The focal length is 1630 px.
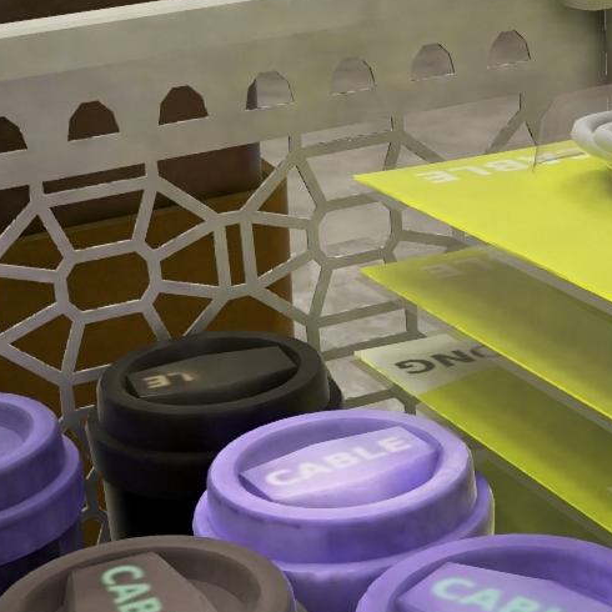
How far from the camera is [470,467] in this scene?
0.890ft

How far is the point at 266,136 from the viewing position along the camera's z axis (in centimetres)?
34.0

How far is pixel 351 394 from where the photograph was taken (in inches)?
83.13

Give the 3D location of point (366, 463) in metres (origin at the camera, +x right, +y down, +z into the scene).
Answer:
(0.010, 0.027, 0.275)

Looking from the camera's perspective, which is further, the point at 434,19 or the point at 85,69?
the point at 434,19

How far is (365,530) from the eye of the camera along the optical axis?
0.256 metres

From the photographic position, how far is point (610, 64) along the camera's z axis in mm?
367

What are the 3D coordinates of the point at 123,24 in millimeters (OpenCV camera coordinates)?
(-36, -55, 321)

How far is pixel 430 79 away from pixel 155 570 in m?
0.147

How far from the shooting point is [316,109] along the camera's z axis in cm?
34.3

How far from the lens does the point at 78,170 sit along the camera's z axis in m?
0.325

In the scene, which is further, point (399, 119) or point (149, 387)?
point (399, 119)

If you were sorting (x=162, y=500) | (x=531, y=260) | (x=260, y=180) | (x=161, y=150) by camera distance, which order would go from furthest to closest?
(x=260, y=180), (x=161, y=150), (x=162, y=500), (x=531, y=260)

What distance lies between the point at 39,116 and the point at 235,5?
0.150 ft

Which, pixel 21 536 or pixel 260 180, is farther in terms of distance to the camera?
pixel 260 180

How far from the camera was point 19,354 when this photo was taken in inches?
12.99

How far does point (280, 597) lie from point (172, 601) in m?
0.016

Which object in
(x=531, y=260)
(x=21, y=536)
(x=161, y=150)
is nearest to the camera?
(x=531, y=260)

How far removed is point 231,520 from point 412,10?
131 millimetres

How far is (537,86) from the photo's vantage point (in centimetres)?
36.3

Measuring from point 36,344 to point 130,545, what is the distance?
0.446 m

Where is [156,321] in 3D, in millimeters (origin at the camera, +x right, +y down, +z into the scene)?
(-31, 3, 340)

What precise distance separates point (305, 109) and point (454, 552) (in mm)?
128
